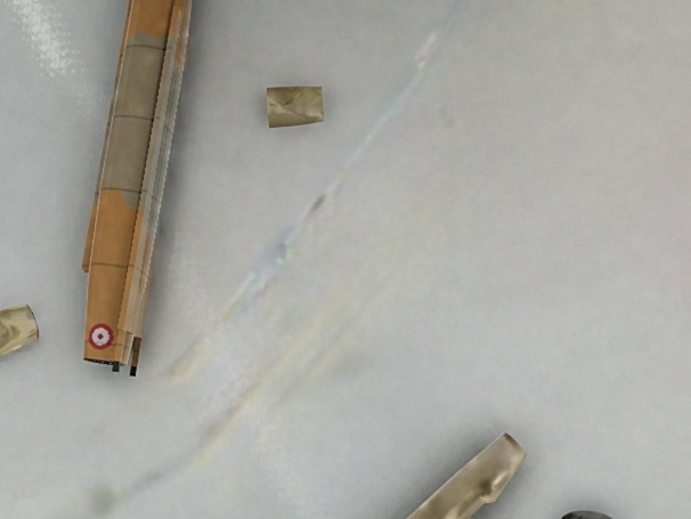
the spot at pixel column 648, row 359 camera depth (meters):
0.246
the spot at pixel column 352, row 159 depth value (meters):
0.254
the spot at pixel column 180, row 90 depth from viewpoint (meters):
0.255
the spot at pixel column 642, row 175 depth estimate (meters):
0.255
